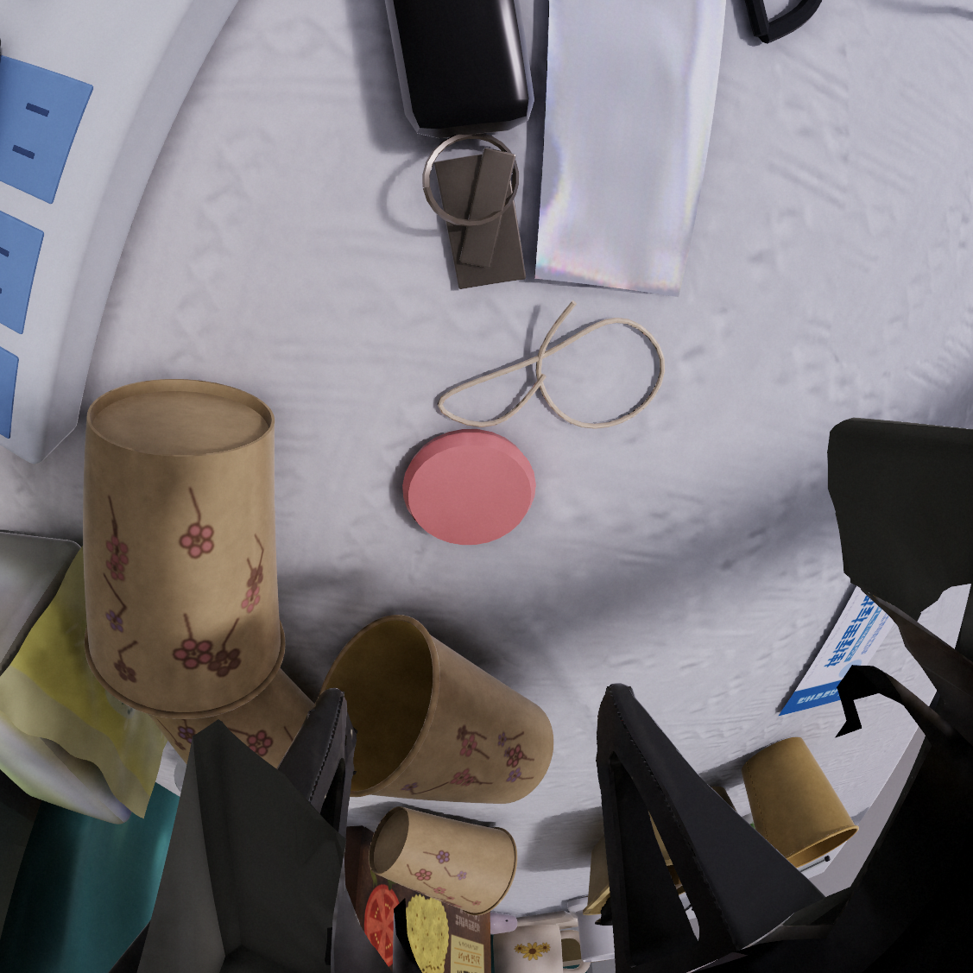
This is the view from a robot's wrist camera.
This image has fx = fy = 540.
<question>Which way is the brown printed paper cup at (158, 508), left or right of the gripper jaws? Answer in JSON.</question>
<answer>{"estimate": "left"}</answer>
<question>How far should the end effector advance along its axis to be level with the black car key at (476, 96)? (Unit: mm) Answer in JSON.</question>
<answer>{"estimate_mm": 64}</answer>
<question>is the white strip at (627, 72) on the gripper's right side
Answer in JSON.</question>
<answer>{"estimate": true}</answer>
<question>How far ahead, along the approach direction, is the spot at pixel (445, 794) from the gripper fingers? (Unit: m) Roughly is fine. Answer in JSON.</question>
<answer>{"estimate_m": 0.02}</answer>
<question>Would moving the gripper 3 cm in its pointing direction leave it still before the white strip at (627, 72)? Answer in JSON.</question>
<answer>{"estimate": true}</answer>
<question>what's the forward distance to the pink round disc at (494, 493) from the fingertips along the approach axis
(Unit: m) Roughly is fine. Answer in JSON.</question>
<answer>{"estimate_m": 0.07}</answer>
